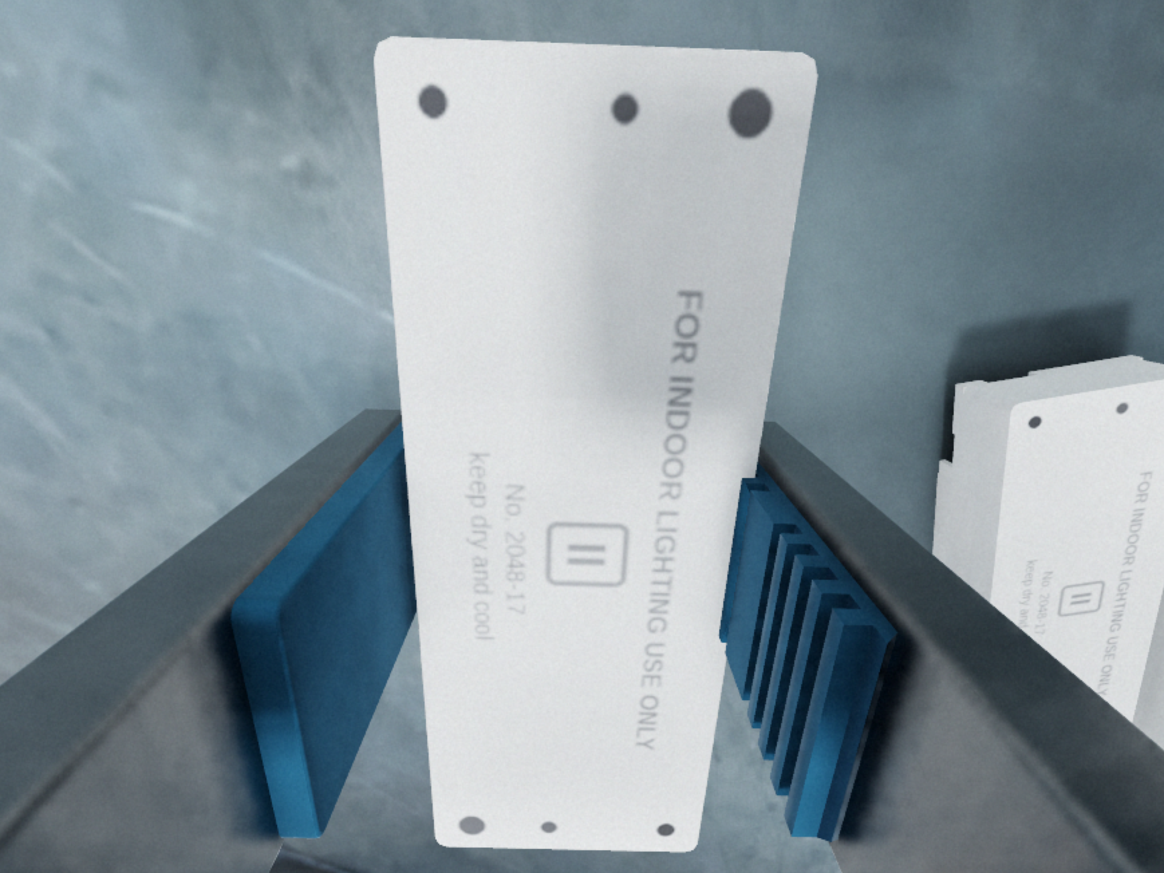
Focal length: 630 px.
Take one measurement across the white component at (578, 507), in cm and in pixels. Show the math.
True span: about 9.3 cm
Opposite edges: (565, 848), (596, 44)
Apparent span = sqrt((596 - 565)^2 + (848 - 44)^2) = 805 px
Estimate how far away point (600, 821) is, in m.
0.087
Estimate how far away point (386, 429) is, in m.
0.074
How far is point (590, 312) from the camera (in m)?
0.060
